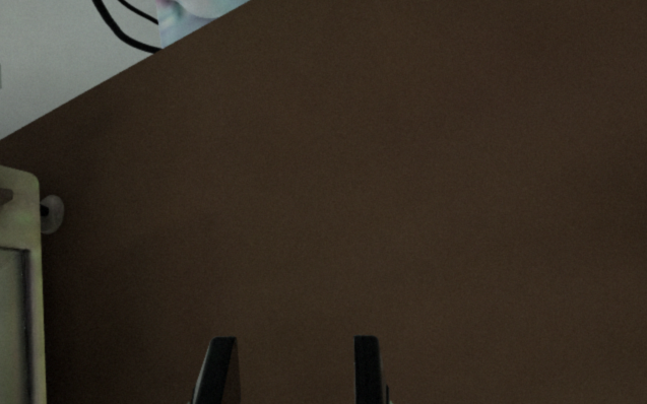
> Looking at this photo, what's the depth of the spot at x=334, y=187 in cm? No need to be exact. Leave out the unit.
43
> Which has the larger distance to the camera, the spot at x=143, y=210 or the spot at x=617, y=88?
spot at x=143, y=210
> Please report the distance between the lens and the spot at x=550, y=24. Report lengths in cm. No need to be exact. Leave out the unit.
38
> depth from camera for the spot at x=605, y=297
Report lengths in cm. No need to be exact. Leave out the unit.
34
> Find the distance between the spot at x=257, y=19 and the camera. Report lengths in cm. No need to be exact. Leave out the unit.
49
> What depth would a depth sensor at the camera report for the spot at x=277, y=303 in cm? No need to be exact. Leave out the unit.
44
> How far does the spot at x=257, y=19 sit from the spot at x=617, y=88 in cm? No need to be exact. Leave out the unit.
25
